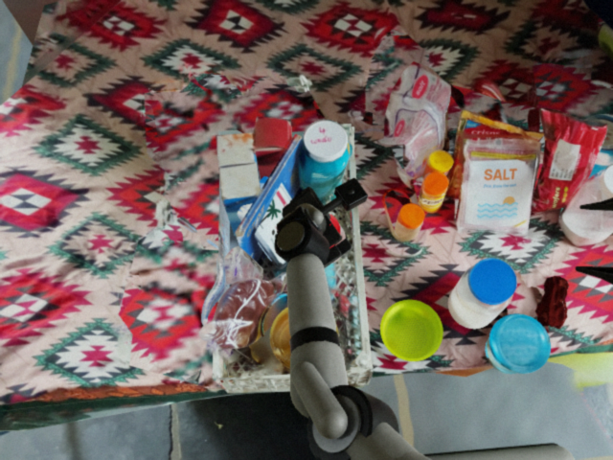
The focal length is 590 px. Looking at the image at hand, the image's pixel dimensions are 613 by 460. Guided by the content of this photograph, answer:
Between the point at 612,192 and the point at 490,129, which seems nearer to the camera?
the point at 612,192

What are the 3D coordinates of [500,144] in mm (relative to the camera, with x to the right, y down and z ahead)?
(382, -169, 1170)

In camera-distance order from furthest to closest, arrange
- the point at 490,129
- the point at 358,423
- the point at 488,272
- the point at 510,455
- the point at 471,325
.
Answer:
the point at 510,455 → the point at 490,129 → the point at 471,325 → the point at 488,272 → the point at 358,423

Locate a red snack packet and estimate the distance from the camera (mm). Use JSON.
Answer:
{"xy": [560, 131], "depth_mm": 1123}

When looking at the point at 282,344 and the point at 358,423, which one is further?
the point at 282,344

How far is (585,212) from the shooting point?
1132 mm

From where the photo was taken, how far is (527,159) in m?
1.175

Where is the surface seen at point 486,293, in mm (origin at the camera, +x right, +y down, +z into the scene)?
(301, 107, 995)

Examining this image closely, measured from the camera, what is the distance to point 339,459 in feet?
2.069

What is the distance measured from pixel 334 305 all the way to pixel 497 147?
448 millimetres

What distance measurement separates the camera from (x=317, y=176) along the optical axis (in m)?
1.160

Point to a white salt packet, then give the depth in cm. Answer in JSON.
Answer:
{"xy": [502, 202], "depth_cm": 119.1}

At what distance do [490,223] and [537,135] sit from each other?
19.6 cm

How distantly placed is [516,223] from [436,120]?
0.267 meters

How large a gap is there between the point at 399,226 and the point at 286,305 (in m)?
0.279

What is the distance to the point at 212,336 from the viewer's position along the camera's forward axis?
97.4 centimetres

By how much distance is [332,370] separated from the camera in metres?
0.710

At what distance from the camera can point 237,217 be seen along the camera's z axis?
1.145 meters

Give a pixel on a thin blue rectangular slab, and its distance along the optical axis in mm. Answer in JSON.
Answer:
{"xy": [288, 160], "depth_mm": 1103}

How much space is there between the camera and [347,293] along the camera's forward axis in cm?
117.5
